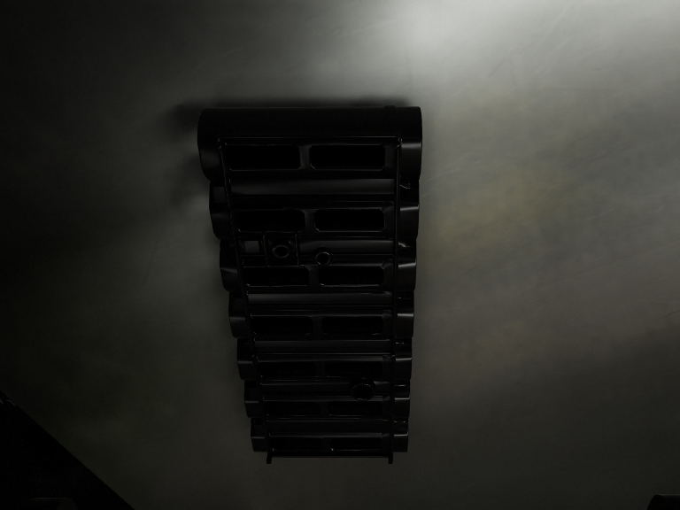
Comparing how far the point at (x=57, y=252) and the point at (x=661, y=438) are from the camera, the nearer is the point at (x=57, y=252).
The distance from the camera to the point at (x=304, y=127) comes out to one hundred sixty-eight millimetres.
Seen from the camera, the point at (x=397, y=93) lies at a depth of one hundred eighty millimetres.
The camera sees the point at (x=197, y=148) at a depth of one hundred ninety-four millimetres.
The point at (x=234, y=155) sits one hundred ninety millimetres from the camera.
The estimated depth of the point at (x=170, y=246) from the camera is two hundred sixteen millimetres.
